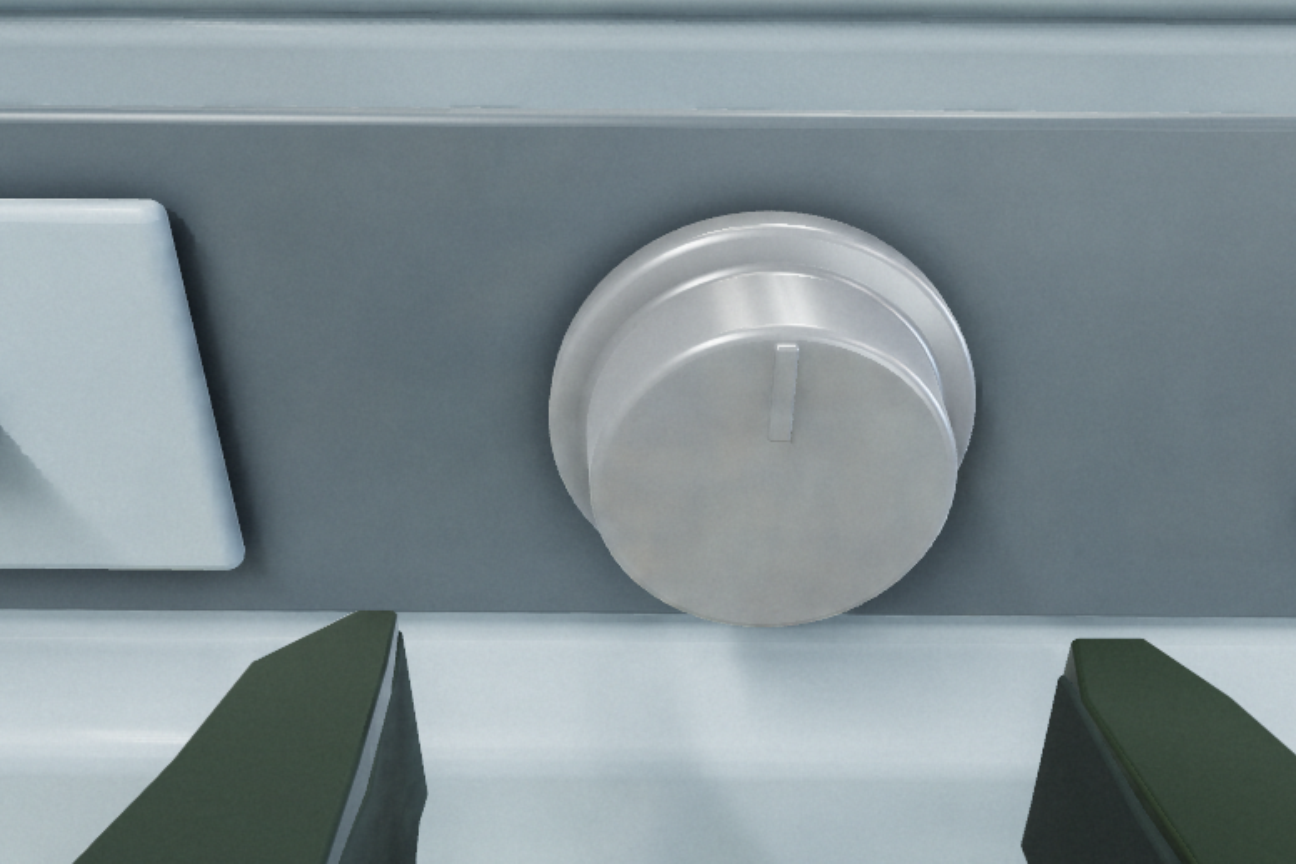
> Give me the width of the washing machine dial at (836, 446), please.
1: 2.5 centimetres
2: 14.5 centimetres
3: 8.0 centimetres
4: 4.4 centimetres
4: 4.4 centimetres
